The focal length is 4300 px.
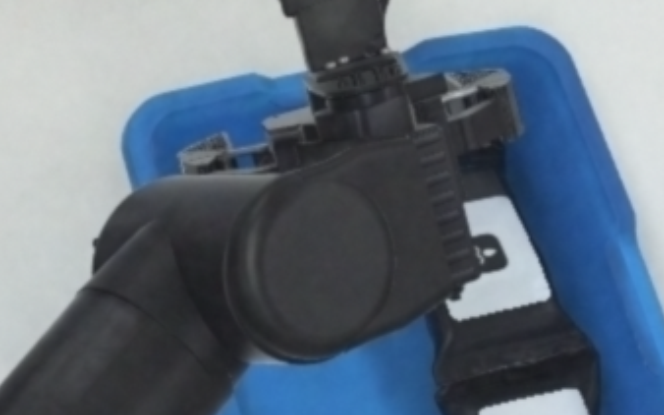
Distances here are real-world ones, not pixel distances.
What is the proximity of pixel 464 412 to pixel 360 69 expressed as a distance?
1.158ft

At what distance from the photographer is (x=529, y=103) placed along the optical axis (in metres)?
2.18

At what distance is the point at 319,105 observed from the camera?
184.1 cm

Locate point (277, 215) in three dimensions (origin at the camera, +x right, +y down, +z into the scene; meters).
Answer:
(-0.021, 0.003, 1.672)

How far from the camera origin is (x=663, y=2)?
7.485 ft

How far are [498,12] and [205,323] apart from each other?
1.950 feet

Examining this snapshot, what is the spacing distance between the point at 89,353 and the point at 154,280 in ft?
0.13

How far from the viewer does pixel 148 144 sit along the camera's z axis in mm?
2091

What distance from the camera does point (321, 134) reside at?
178.0 cm

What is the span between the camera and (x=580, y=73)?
2251 millimetres

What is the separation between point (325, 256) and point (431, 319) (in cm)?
45.1

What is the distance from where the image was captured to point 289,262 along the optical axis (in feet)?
5.49

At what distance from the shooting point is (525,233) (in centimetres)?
215.5

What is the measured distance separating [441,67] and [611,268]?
13.4 cm

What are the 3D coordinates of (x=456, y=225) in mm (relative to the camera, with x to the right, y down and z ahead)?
(52, 7, 1783)

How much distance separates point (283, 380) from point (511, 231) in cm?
13.7

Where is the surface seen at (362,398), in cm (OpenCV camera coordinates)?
(1.5, 9.5, 213.8)

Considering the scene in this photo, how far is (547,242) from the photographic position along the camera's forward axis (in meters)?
2.18
